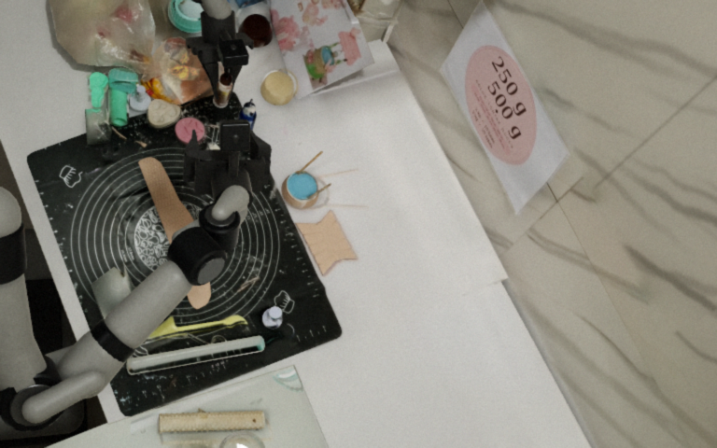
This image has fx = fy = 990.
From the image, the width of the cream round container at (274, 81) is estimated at six centimetres.
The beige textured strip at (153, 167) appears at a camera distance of one hundred seventy-six centimetres.
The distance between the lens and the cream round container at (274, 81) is one hundred eighty-six centimetres.
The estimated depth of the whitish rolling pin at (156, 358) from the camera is one hundred sixty-one centimetres.
